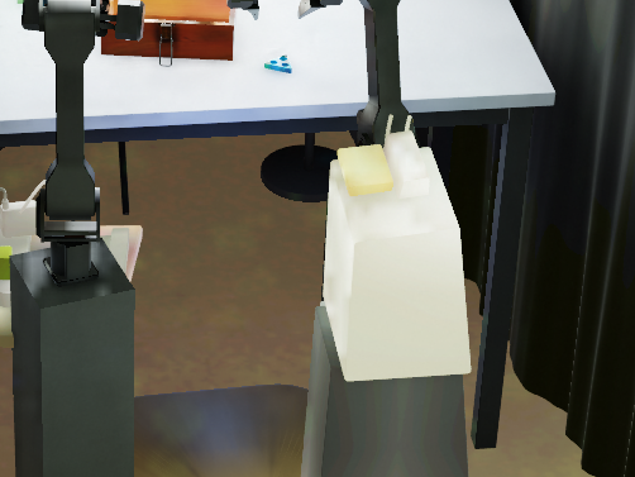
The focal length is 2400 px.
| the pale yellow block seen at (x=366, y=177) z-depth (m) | 3.25 |
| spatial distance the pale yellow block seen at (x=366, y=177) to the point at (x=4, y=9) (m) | 1.05 |
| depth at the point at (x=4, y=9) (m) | 4.06 |
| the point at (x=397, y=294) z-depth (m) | 3.22 |
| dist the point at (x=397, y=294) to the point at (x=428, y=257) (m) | 0.07 |
